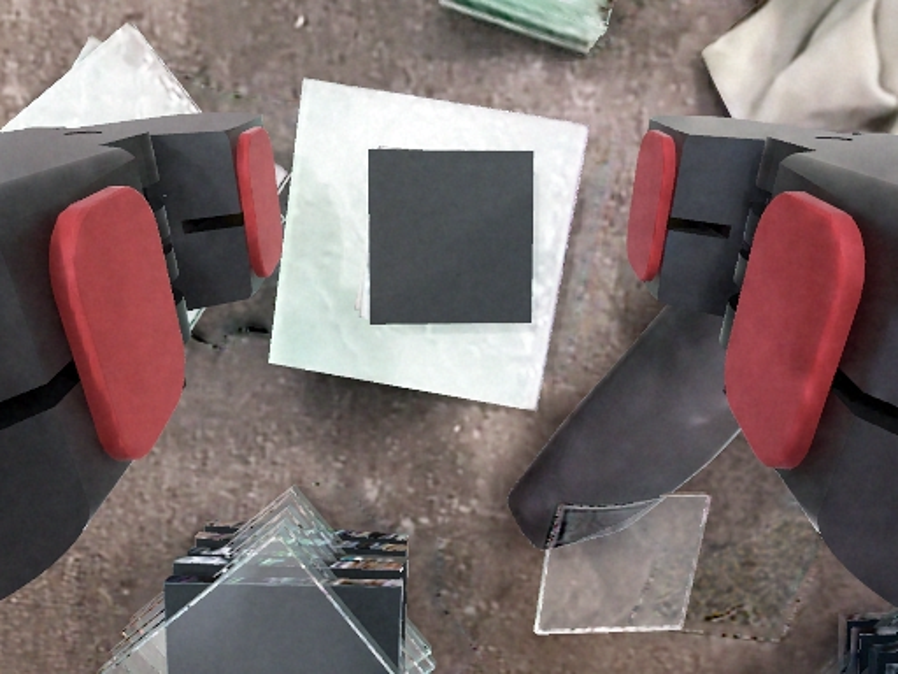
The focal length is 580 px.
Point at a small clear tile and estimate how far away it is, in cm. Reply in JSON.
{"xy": [577, 590], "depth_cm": 23.8}
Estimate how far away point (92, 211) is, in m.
0.067
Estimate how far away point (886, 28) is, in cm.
19.5
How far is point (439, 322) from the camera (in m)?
0.163
